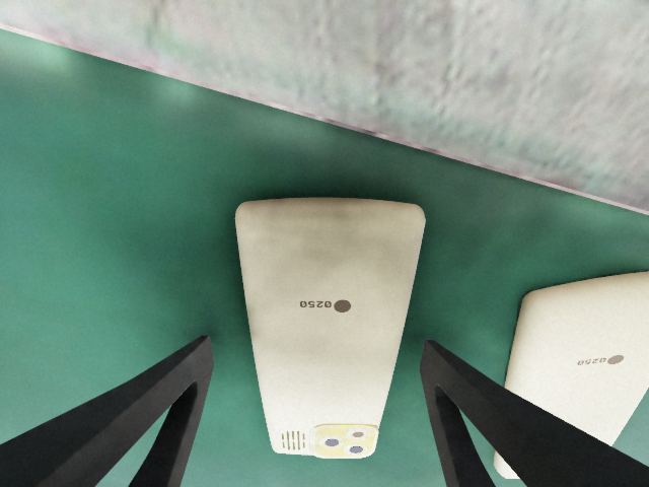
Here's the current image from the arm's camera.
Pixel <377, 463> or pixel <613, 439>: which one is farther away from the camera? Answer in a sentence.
In terms of distance to the camera, between pixel <377, 463> and pixel <613, 439> the larger belongs to pixel <377, 463>.

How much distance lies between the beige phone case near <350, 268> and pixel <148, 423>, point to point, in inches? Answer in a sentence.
The 3D distance between the beige phone case near <350, 268> and pixel <148, 423> comes to 2.4 inches.

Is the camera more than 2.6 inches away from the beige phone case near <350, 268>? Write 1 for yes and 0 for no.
1

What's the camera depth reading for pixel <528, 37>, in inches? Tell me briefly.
The distance from the camera to pixel <528, 37> is 2.6 inches.

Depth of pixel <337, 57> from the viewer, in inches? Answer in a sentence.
In this image, the depth of pixel <337, 57> is roughly 2.7 inches.

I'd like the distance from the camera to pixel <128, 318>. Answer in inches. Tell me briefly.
Pixel <128, 318> lies at roughly 4.6 inches from the camera.

